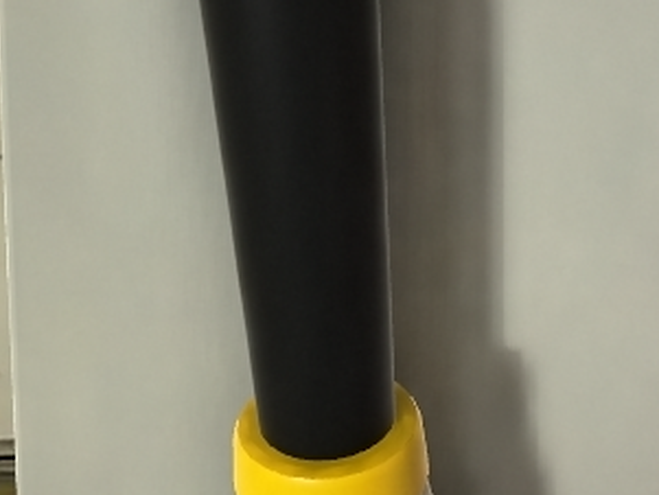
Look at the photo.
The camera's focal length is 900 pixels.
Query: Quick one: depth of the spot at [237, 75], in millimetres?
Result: 70
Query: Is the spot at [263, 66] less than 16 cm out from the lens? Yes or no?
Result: Yes.
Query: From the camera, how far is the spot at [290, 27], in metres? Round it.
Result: 0.07
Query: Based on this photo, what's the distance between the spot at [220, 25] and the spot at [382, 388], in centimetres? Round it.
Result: 4
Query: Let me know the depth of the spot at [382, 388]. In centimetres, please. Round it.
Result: 9
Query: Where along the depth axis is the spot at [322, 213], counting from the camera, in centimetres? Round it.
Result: 7
